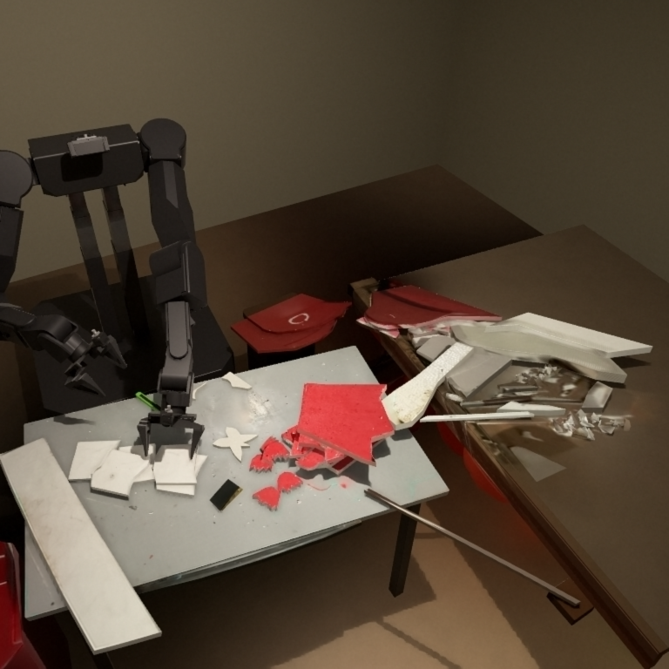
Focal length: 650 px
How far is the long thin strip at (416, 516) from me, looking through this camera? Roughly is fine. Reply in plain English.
The z-distance from the camera to the long thin strip at (416, 516) is 1.4 m.

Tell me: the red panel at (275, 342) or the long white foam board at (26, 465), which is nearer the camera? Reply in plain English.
When the red panel at (275, 342) and the long white foam board at (26, 465) are compared by distance to the camera, the closer is the long white foam board.

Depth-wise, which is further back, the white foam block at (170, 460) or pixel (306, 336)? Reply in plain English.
Measured from the camera, the farther of the white foam block at (170, 460) and pixel (306, 336) is pixel (306, 336).

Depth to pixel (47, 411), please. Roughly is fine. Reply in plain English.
The distance between the lens and pixel (47, 411) is 2.0 m.

